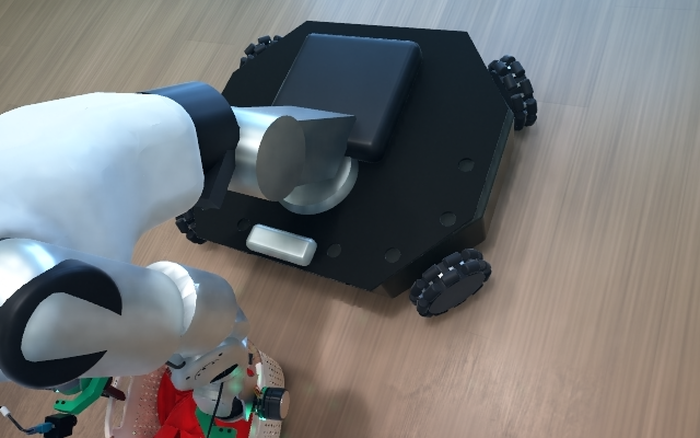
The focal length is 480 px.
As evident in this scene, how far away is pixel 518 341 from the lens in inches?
33.40

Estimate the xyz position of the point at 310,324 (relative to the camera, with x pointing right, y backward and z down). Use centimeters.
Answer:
(-8.0, -97.4, 21.3)

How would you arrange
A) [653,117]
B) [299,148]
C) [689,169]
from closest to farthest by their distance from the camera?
[299,148]
[689,169]
[653,117]

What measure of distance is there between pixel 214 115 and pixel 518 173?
0.641 metres

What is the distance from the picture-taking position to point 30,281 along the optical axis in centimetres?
28.0

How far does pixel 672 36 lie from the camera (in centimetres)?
101.1

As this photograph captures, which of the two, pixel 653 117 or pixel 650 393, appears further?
pixel 653 117

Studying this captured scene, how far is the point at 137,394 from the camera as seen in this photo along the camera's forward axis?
2.962ft

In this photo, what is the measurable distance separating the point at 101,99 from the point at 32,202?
0.188 m

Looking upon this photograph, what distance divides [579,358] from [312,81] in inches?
27.51

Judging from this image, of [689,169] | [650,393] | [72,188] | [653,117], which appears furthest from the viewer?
[653,117]

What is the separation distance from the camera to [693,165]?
0.888 m

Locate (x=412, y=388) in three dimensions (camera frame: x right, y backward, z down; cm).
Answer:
(11.3, -86.6, 30.3)

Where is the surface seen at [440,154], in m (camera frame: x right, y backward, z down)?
(0.163, -0.873, -0.116)

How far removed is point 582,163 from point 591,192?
0.064m

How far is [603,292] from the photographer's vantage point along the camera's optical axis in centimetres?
84.2

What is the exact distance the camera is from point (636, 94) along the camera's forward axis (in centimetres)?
98.0

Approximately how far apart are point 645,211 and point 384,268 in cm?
49.4

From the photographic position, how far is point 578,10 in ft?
3.635

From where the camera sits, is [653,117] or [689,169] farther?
[653,117]

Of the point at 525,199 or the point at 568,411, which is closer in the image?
the point at 568,411

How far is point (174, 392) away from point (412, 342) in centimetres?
48.3

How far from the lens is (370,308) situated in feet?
3.123
